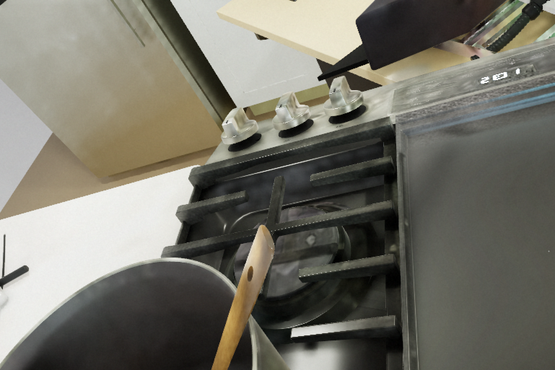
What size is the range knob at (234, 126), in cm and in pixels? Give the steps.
True span ≈ 3.7 cm
Endpoints: (225, 118), (246, 138)
Span in the image = √((246 - 225)² + (138 - 118)²) = 29 px
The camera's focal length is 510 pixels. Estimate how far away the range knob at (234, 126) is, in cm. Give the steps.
Distance = focal length · true span / span in the image = 510 · 3.7 / 29 = 65.1 cm
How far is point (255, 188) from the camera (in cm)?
61.3
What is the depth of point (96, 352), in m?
0.35
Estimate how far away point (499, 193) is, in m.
0.42
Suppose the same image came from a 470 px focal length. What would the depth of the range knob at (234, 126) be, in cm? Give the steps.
Distance = focal length · true span / span in the image = 470 · 3.7 / 29 = 60.0 cm
